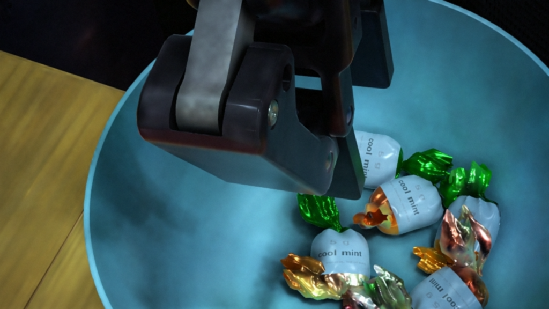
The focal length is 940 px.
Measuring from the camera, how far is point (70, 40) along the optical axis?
4.627 feet

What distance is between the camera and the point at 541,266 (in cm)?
33.1

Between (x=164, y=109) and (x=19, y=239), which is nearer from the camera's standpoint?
(x=164, y=109)

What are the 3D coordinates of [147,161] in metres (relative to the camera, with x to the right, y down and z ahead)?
(-0.048, 0.003, 0.354)

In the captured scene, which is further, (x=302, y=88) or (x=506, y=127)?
(x=506, y=127)

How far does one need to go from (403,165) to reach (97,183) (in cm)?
12.4

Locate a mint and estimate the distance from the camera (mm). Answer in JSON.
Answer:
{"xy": [342, 251], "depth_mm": 354}

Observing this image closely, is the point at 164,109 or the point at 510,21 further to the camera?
the point at 510,21

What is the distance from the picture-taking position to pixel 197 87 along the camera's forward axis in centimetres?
18.4

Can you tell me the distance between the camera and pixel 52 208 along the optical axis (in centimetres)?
39.4

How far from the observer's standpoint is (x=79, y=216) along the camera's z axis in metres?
0.391

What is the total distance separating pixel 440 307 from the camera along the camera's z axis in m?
0.337

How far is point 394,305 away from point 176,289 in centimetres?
8.1

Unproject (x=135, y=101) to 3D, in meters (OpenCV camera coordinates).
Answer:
(-0.050, -0.019, 0.341)

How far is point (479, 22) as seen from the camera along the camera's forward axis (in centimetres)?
34.0

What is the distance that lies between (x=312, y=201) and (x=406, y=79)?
2.44 inches

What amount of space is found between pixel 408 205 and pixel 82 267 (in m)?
0.132

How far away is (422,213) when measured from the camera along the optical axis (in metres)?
0.360
